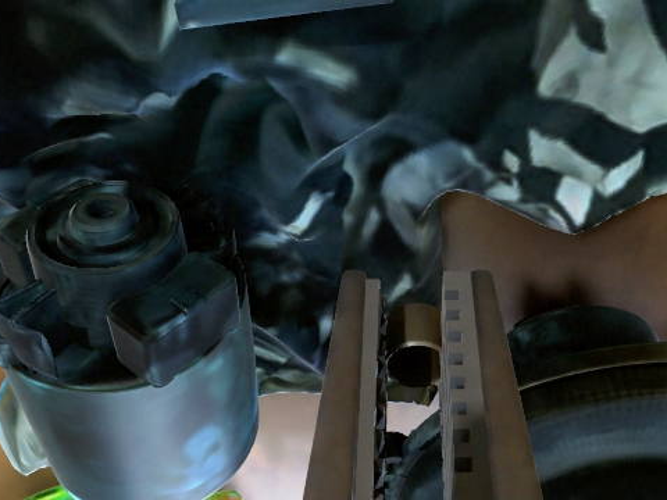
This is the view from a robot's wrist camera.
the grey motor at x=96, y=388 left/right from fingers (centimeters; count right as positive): -7.6
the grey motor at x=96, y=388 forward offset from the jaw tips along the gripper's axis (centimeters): 3.5
